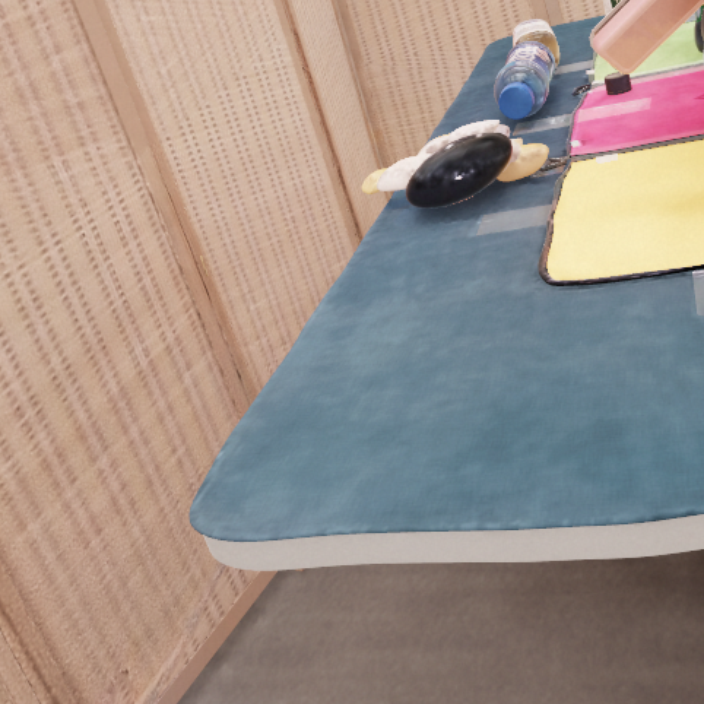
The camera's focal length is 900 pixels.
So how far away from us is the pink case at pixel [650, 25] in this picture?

Roughly 701 mm from the viewpoint.

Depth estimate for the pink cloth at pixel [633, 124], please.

Maybe 962 mm.

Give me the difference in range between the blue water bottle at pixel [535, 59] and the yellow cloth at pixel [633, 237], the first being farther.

The blue water bottle at pixel [535, 59] sits 424 mm further back.

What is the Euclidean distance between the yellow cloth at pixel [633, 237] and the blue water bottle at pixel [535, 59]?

Straight line: 516 mm.

